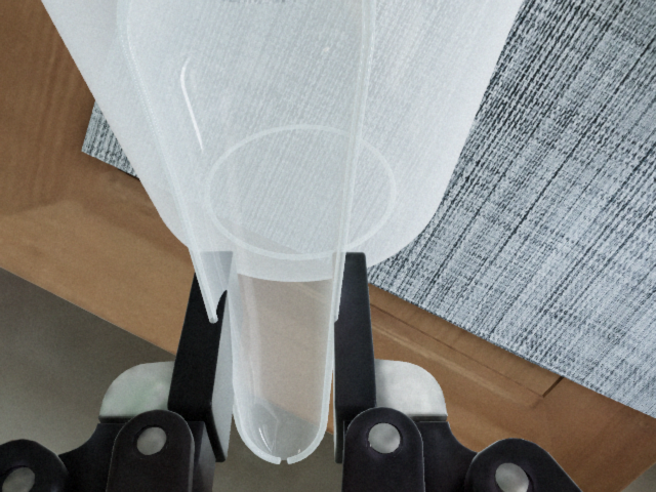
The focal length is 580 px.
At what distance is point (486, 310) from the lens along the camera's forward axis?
296 millimetres

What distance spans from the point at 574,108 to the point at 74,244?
0.839 ft

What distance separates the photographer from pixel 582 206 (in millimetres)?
266

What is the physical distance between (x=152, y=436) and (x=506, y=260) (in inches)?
8.95

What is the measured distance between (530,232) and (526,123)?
53 millimetres

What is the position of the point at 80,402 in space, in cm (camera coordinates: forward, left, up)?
(59.9, 25.6, -16.2)

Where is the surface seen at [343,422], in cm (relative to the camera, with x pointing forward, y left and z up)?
(9.6, -0.3, -2.9)

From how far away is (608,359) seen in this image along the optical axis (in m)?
0.299

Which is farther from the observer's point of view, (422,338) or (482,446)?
(482,446)

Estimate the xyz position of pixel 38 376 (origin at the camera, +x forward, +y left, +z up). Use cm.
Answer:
(59.9, 29.9, -13.5)

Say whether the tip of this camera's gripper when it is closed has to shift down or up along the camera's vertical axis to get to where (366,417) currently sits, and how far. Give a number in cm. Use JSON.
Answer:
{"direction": "down", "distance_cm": 1.9}

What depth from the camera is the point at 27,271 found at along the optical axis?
32.1 centimetres

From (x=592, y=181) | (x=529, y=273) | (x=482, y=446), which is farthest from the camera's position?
(x=482, y=446)

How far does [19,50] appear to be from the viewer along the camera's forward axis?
26.6 centimetres

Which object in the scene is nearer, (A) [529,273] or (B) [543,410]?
(A) [529,273]

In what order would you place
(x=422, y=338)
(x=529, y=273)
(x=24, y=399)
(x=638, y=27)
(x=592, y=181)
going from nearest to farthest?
(x=638, y=27) < (x=592, y=181) < (x=529, y=273) < (x=422, y=338) < (x=24, y=399)

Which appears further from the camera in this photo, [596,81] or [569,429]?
[569,429]

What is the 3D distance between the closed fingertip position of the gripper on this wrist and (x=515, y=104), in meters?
0.167

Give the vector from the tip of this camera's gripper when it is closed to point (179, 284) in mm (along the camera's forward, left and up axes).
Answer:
(184, 71, -13)

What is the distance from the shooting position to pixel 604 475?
0.335 meters

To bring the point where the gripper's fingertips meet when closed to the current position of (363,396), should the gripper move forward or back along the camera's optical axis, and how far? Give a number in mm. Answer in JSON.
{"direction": "back", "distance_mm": 33}

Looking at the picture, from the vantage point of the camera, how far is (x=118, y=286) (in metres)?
0.318

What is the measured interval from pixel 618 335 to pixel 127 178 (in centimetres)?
25.9

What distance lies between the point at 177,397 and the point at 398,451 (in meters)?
0.037

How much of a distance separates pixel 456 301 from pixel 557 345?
0.058 m

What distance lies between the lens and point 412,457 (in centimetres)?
8.5

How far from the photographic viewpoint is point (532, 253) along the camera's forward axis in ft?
0.918
